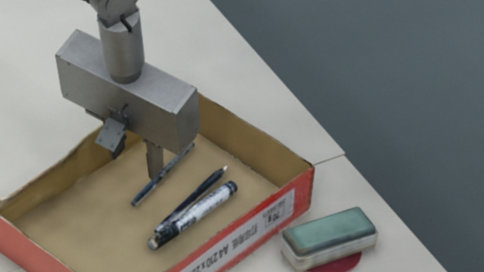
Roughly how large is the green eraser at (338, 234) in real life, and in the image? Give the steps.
Real size ≈ 11.5 cm
Endpoints: (281, 254), (372, 223)
Size in the image = √((372 − 281)² + (254 − 223)²) = 96 px
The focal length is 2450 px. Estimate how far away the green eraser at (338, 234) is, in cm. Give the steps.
Depth = focal length × real size / size in the image = 2450 × 11.5 / 96 = 293.5 cm
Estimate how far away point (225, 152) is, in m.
3.032
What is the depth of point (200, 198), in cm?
297.3
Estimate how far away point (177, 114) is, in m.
2.724
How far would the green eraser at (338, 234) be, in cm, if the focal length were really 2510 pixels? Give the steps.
Depth = focal length × real size / size in the image = 2510 × 11.5 / 96 = 300.7 cm
